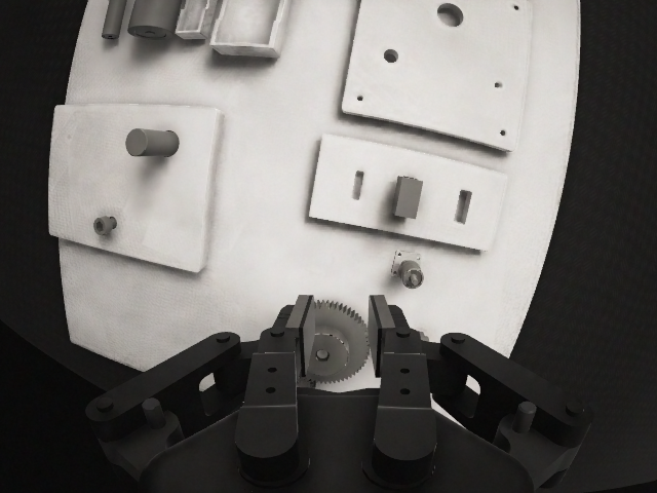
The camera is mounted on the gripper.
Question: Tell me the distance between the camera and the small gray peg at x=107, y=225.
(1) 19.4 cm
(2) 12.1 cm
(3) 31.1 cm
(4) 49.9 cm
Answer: (1)

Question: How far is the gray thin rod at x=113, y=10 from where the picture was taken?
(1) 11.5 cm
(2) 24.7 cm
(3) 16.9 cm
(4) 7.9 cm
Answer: (3)

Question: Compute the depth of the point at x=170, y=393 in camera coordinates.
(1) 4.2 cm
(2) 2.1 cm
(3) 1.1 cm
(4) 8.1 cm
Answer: (4)

